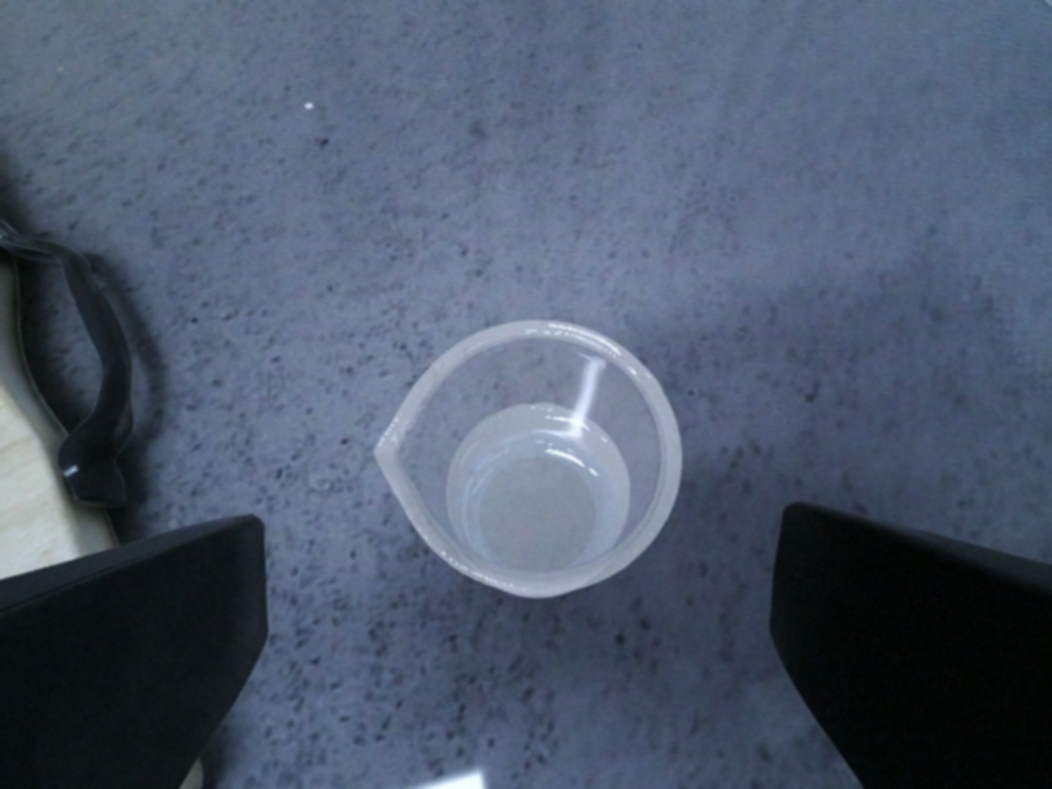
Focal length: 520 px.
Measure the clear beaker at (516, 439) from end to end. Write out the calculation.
Real size ≈ 4.9 cm
Endpoints: (430, 367), (646, 547)
Size in pixels = sqrt((646 - 430)^2 + (547 - 367)^2) = 281 px
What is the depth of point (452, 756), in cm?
12.2
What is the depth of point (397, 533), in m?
0.144
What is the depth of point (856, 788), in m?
0.119
